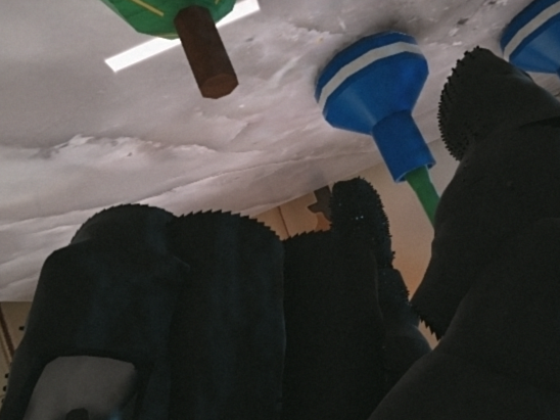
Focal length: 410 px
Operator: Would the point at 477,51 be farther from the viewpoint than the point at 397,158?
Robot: No.
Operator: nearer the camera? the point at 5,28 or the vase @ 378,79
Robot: The point at 5,28.
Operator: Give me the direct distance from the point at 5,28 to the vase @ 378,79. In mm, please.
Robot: Around 208 mm.
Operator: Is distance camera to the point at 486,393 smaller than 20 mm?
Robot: No.
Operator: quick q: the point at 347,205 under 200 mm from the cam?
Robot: Yes.
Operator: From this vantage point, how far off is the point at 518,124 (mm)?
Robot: Around 63 mm.
